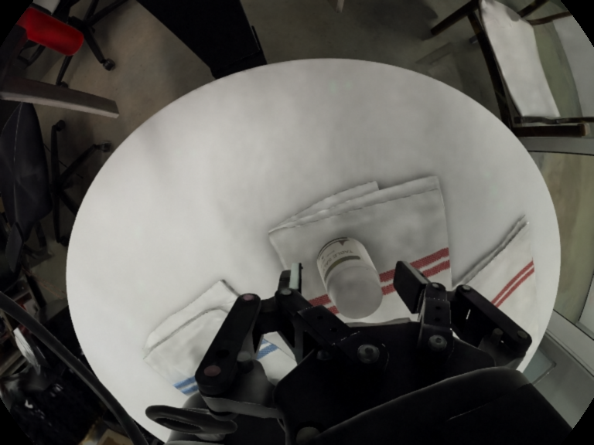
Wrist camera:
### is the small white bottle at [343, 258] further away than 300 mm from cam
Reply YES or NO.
NO

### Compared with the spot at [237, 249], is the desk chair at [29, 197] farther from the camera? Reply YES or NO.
YES

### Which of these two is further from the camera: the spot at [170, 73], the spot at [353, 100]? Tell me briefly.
Probably the spot at [170, 73].

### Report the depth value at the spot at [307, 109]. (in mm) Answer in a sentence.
It's 178 mm away.

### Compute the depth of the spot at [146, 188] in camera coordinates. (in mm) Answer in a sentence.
It's about 193 mm away.

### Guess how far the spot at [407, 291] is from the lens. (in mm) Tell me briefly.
Close to 134 mm.

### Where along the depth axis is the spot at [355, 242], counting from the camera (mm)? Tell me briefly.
Looks like 185 mm.

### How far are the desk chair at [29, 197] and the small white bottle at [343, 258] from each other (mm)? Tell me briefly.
Looks like 1016 mm.

